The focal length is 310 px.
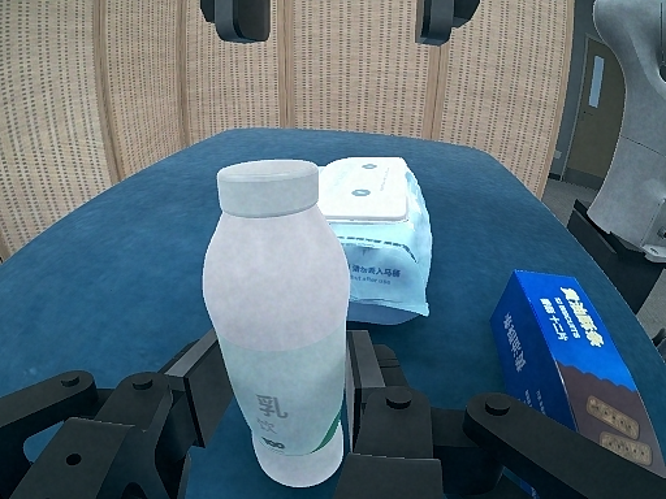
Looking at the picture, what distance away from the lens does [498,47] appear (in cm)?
76.6

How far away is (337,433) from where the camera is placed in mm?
97

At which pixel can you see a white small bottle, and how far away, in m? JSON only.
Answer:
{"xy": [250, 264], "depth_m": 0.057}

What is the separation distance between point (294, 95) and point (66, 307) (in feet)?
3.548

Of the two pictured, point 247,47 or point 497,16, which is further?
point 247,47

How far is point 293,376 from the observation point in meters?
0.066

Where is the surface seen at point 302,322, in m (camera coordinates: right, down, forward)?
(-0.006, 0.015, 0.060)

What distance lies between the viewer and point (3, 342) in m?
0.137

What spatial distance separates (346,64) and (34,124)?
39.19 inches

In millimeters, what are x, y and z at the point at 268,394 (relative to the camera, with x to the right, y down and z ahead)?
(-16, 35, 68)

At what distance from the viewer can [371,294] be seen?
16.2 centimetres

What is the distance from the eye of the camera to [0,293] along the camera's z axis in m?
0.181

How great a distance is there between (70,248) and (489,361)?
411 mm

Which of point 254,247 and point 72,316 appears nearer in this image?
point 254,247

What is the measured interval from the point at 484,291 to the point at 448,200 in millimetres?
189

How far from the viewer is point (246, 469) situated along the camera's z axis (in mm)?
112

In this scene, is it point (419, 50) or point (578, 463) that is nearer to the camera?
point (578, 463)

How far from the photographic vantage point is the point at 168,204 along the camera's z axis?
0.351 metres
